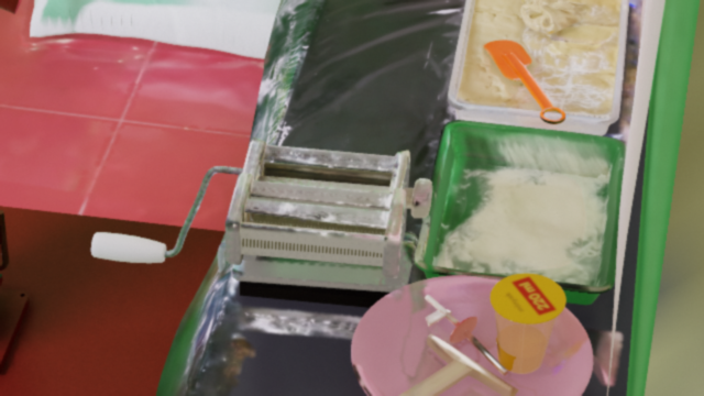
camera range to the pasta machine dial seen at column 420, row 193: 7 ft
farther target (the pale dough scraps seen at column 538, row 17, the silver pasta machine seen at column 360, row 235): the pale dough scraps
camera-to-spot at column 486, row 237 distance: 8 ft
